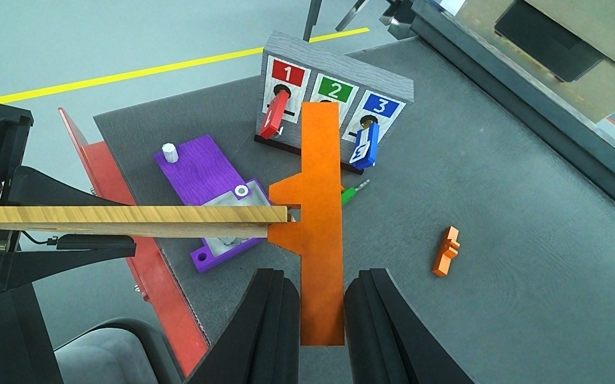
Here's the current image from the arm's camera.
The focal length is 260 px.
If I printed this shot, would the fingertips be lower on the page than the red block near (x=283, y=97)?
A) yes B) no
A) yes
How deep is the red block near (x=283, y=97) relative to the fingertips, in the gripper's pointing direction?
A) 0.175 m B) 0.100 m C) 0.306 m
C) 0.306 m
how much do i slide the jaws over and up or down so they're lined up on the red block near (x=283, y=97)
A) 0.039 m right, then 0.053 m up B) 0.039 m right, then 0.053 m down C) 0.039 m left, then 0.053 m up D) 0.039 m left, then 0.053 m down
C) 0.039 m left, then 0.053 m up
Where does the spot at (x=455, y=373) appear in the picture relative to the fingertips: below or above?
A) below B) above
A) below
